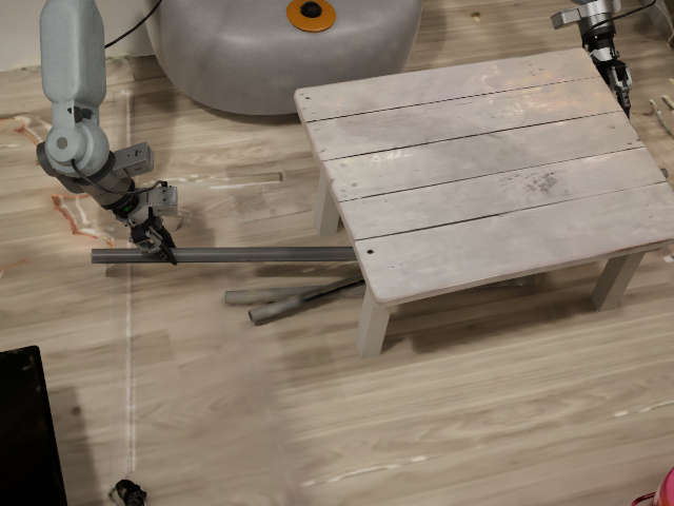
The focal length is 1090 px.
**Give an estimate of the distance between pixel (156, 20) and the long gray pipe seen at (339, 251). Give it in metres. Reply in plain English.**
Looks like 0.62 m.

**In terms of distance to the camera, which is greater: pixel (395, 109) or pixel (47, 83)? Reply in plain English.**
Pixel (395, 109) is the more distant one.

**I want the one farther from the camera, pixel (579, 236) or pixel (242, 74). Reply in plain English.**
Farther: pixel (242, 74)

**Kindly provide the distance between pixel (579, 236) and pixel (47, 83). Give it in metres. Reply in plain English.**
I get 0.89 m.

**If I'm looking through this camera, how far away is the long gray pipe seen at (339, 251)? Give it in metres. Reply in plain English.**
About 1.95 m from the camera.

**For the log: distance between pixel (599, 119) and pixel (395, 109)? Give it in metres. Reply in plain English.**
They're about 0.38 m apart.

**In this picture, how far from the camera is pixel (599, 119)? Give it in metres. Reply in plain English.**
I'd estimate 1.99 m.

